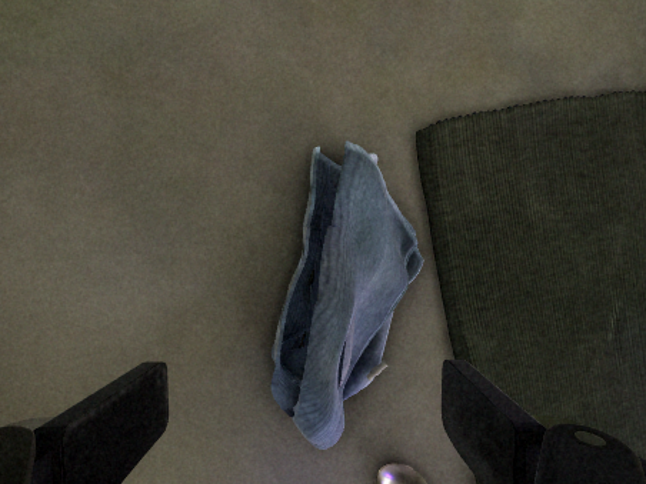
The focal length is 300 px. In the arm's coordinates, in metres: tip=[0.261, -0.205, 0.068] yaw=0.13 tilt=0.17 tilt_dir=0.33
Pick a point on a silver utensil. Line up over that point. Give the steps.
Silver utensil: at (403, 481)
Going straight down, the gripper lands at: (292, 322)
Offset right in the image: about 0.078 m
Offset up in the image: about -0.118 m
Image right, in the arm's axes = (cos(yaw), sin(yaw)) = (cos(0.13), sin(0.13)) = (0.992, 0.130)
Image up, in the arm's axes = (-sin(yaw), cos(yaw)) = (-0.130, 0.992)
Move = offset right * image right + offset up * image up = 0.078 * (0.992, 0.130) + (-0.118) * (-0.130, 0.992) = (0.093, -0.107) m
New position = tip + move = (0.261, -0.205) + (0.093, -0.107) = (0.354, -0.312) m
Distance to move = sqrt(0.093^2 + (-0.107)^2) = 0.142 m
Lined up before the move (within 0.02 m)? 0.142 >= 0.02, so no
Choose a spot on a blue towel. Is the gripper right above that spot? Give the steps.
Blue towel: at (360, 223)
Going straight down, the gripper lands at: (292, 322)
Offset right in the image: about 0.036 m
Offset up in the image: about 0.062 m
Image right, in the arm's axes = (cos(yaw), sin(yaw)) = (cos(0.13), sin(0.13)) = (0.992, 0.130)
Image up, in the arm's axes = (-sin(yaw), cos(yaw)) = (-0.130, 0.992)
Move = offset right * image right + offset up * image up = 0.036 * (0.992, 0.130) + 0.062 * (-0.130, 0.992) = (0.028, 0.066) m
New position = tip + move = (0.261, -0.205) + (0.028, 0.066) = (0.289, -0.139) m
Distance to move = sqrt(0.028^2 + 0.066^2) = 0.072 m
Lined up (within 0.02 m)? 0.072 >= 0.02, so no
